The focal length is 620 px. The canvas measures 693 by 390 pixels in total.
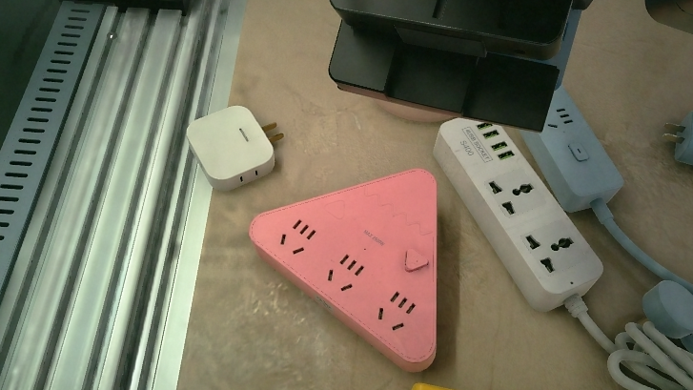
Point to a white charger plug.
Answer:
[230,155]

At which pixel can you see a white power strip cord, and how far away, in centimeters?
(607,345), 41.3 centimeters

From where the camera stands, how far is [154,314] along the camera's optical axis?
44.3 cm

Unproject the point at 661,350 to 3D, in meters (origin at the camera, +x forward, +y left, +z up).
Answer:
(0.397, -0.203, -0.100)

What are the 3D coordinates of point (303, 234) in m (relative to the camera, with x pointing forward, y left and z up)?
(0.423, 0.029, -0.027)

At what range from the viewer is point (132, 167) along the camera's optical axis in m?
0.490

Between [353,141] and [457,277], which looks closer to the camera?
[457,277]

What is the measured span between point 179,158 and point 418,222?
8.55 inches

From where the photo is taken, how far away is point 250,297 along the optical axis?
43.3 cm

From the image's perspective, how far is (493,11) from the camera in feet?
0.534

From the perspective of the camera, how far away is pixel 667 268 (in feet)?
1.511

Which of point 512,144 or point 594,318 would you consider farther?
point 512,144

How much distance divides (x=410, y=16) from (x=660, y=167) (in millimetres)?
421

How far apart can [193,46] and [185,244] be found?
198mm

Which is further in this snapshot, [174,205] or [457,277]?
[174,205]

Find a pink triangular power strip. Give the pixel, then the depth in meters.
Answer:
[372,248], 0.416 meters

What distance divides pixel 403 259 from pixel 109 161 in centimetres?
25.8

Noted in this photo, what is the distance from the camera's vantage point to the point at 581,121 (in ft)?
1.633

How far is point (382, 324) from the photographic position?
0.393 meters

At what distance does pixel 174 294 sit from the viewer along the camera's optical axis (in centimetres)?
45.1
